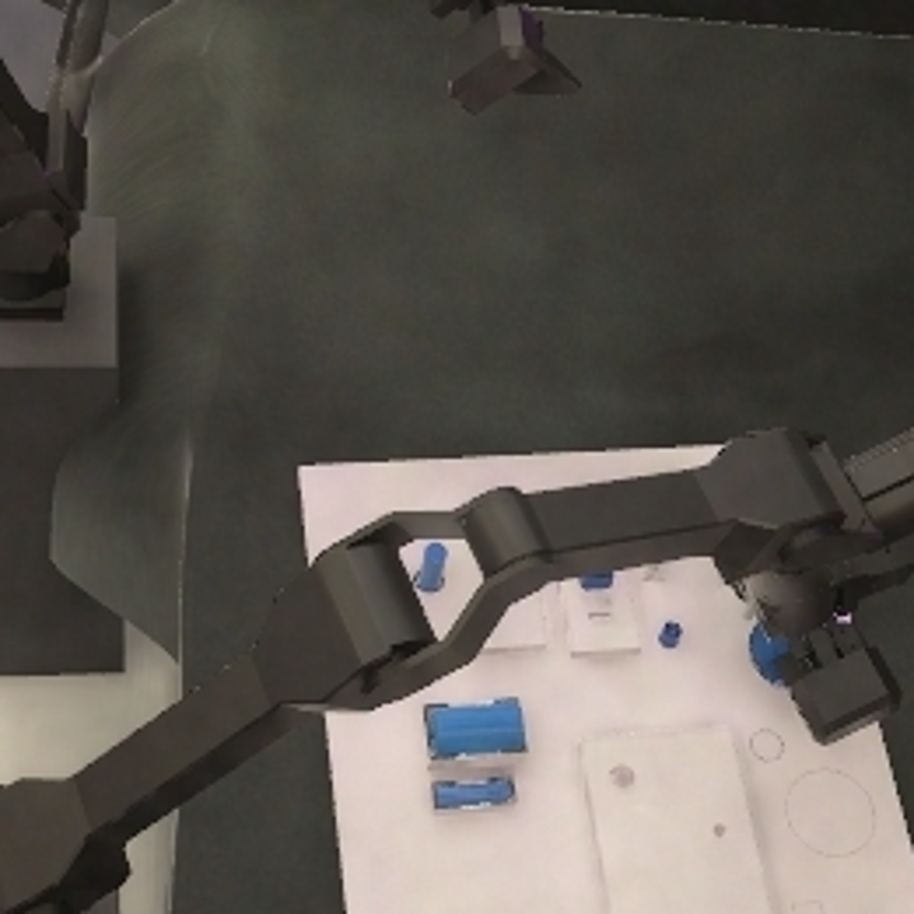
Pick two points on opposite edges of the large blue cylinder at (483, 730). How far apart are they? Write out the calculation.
True size ≈ 6.3 cm
Opposite edges: (430, 730), (525, 730)
Size in pixels = 525 − 430 = 95 px
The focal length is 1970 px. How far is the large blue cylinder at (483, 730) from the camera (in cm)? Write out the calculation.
Depth = focal length × true size ÷ size in pixels = 1970 × 6.3 ÷ 95 = 130.6 cm
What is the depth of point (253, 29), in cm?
164.6
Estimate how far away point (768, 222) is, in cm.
161.8
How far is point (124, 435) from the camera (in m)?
1.493
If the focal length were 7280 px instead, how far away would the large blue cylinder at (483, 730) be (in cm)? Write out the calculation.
Depth = focal length × true size ÷ size in pixels = 7280 × 6.3 ÷ 95 = 482.8 cm
